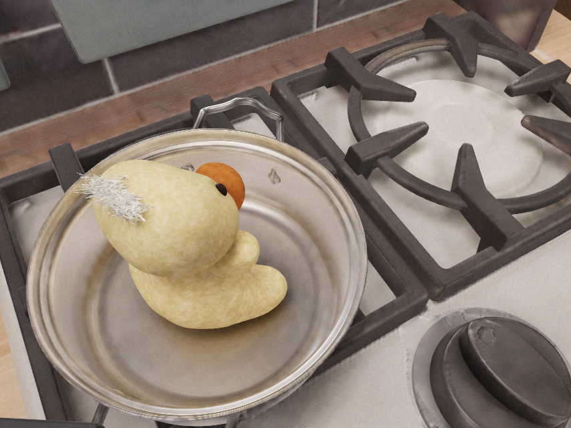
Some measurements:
Tell me the distance from the viewpoint to point (75, 222). I need it in inches. 6.4 inches
What is the direct line distance between the yellow stuffed duck near (202, 249) and point (235, 326) in inches? 2.1 inches
What's the difference between how far point (171, 155) is and how far the yellow stuffed duck near (202, 249) is from the camera in inches? 2.3 inches
I'm wondering how far point (171, 155) is from point (277, 420). I need it in inches. 3.9 inches
Can you measure point (288, 273) to point (6, 290) in inches? 4.4 inches
Where along the depth axis is point (212, 79), counting from the camera in inches? 11.4 inches
Which sits closer to the camera, point (235, 326) or point (6, 290), in this frame? point (235, 326)
